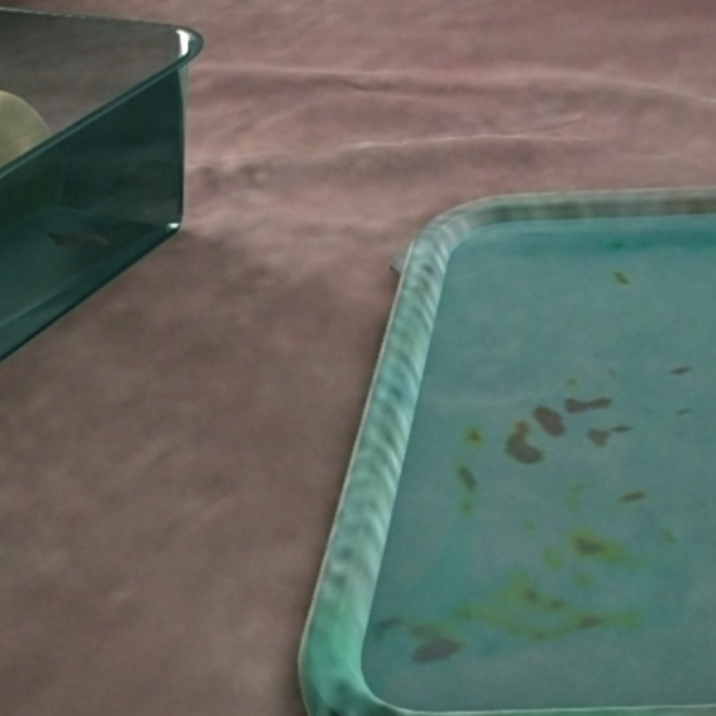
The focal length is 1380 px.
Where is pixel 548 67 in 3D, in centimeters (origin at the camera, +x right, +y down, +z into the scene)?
(5.2, -7.8, 37.8)

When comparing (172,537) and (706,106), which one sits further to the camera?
(706,106)

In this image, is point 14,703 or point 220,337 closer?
point 14,703

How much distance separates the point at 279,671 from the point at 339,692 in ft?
0.06

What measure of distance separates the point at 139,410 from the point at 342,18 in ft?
0.68

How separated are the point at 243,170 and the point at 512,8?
0.12 metres

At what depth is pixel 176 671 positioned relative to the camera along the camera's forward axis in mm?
200

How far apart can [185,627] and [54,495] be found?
0.05 m

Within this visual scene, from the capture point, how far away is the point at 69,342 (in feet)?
0.94

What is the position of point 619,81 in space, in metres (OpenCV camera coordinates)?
(0.068, -0.072, 0.363)

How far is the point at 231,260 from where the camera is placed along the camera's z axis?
30.7 cm

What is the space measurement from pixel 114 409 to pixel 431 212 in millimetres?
92

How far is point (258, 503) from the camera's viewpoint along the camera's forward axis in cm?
23.2

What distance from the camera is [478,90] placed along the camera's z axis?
0.37 meters

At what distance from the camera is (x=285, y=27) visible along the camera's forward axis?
43.3 cm

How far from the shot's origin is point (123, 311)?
11.54 inches

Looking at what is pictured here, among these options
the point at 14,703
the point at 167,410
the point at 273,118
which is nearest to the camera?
the point at 14,703

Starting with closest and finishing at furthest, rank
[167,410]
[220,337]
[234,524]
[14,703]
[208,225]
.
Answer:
1. [14,703]
2. [234,524]
3. [167,410]
4. [220,337]
5. [208,225]

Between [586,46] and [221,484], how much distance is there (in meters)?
0.20

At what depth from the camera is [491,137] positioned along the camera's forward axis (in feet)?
1.11

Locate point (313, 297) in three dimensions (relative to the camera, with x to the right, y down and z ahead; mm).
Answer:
(-9, -12, 287)

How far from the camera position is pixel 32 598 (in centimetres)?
21.7
